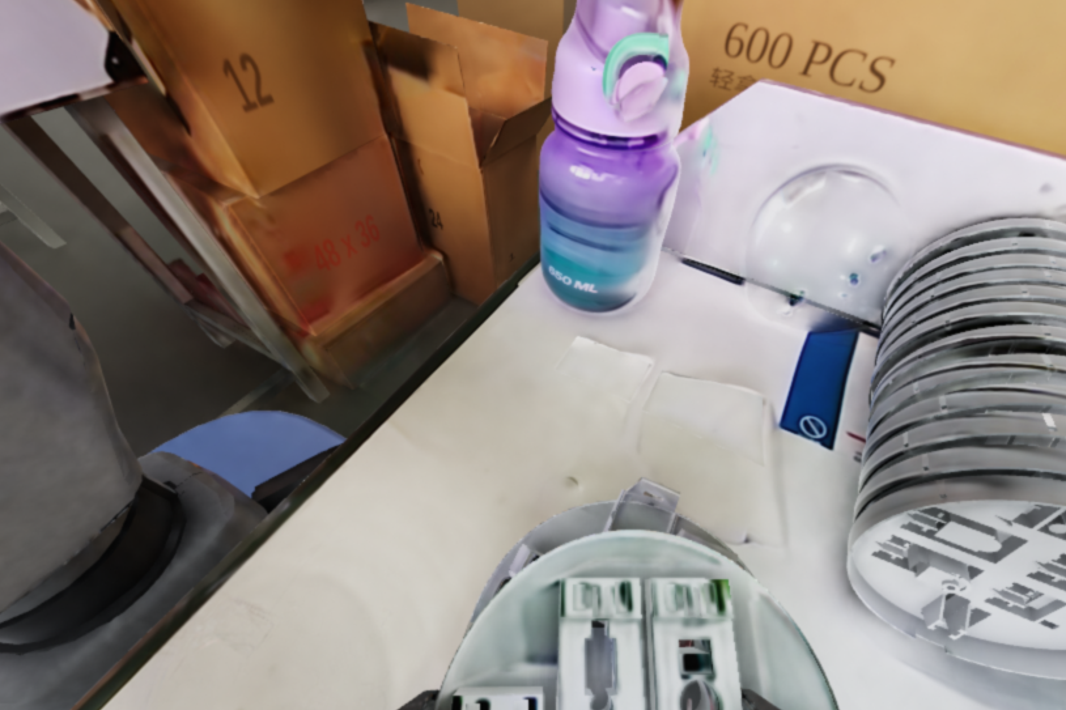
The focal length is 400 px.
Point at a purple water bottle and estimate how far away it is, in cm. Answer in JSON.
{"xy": [621, 220], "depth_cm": 24.1}
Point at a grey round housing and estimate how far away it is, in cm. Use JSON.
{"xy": [1045, 518], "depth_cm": 14.8}
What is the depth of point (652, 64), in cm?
18.0
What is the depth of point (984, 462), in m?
0.151
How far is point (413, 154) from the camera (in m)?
1.057
